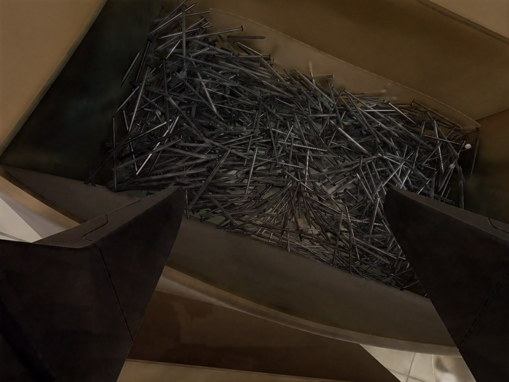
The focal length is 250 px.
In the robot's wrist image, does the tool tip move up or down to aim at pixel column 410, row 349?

That's a move down.

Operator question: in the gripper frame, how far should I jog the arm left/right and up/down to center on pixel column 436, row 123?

The in-plane displacement from the gripper axis to pixel column 436, row 123 amounts to 227 mm to the right and 21 mm down.

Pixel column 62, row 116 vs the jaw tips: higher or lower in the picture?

In the picture, pixel column 62, row 116 appears higher than the jaw tips.

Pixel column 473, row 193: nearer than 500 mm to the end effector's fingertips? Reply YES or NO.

YES

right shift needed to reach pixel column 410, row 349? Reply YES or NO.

YES

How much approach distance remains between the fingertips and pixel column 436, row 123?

I'd say 253 mm.

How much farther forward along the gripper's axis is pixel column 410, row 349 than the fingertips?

Pixel column 410, row 349: 9 mm.

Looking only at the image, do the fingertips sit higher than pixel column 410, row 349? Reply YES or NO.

YES.

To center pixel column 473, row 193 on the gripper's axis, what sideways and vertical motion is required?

Move the gripper 254 mm to the right and 93 mm down.

